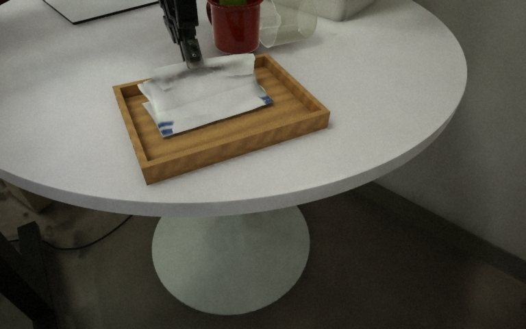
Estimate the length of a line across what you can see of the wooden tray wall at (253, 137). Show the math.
True size ≈ 21.3 cm
Edge pixels: (150, 169), (324, 117)
Apparent size = √((324 − 150)² + (169 − 117)²) = 182 px
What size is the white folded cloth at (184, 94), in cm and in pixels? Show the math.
True size ≈ 15.4 cm
Edge pixels: (144, 107), (255, 73)
Apparent size = √((255 − 144)² + (107 − 73)²) = 116 px
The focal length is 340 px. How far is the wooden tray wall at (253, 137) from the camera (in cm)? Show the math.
Distance = focal length × true size / apparent size = 340 × 21.3 / 182 = 39.8 cm
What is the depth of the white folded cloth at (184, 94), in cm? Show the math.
Distance = focal length × true size / apparent size = 340 × 15.4 / 116 = 45.1 cm
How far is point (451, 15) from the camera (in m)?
0.82
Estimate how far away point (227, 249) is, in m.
1.09
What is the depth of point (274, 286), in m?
1.05
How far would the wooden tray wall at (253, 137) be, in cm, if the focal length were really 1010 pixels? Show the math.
Distance = focal length × true size / apparent size = 1010 × 21.3 / 182 = 118.2 cm
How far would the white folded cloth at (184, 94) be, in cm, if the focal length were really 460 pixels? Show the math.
Distance = focal length × true size / apparent size = 460 × 15.4 / 116 = 61.1 cm
